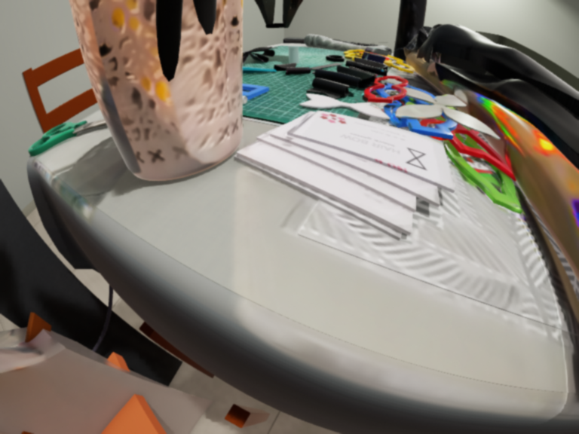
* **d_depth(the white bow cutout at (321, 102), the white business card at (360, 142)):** 0.062m
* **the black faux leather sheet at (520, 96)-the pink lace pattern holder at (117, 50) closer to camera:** the pink lace pattern holder
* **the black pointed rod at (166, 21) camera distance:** 0.068m
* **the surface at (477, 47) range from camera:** 0.188m
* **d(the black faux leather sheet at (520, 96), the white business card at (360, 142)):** 0.175m
